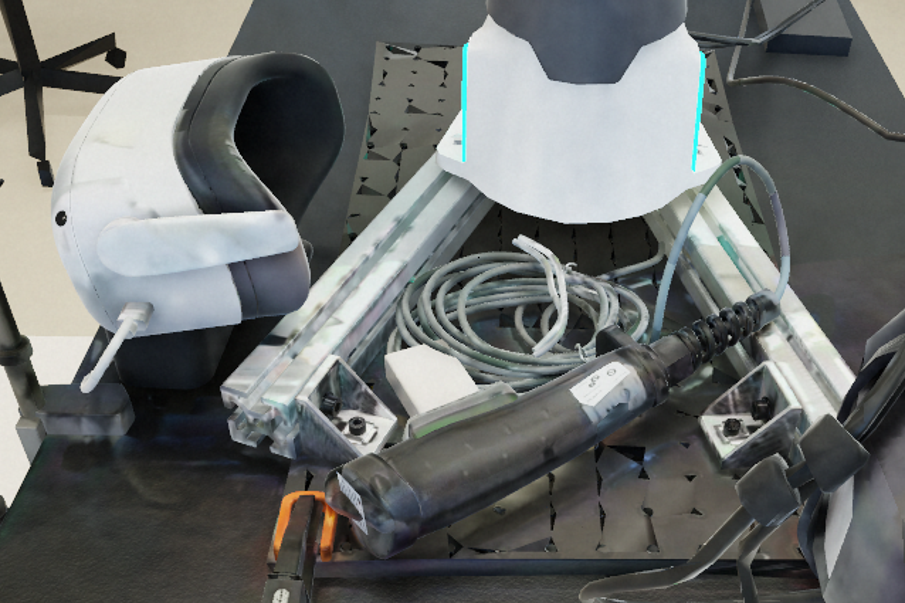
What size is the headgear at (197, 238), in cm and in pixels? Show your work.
True span ≈ 18.4 cm
Endpoints: (197, 61), (197, 387)
Span in pixels = 387 − 61 = 326 px
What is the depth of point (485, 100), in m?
0.65
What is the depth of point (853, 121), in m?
0.91
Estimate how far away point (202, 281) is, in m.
0.53
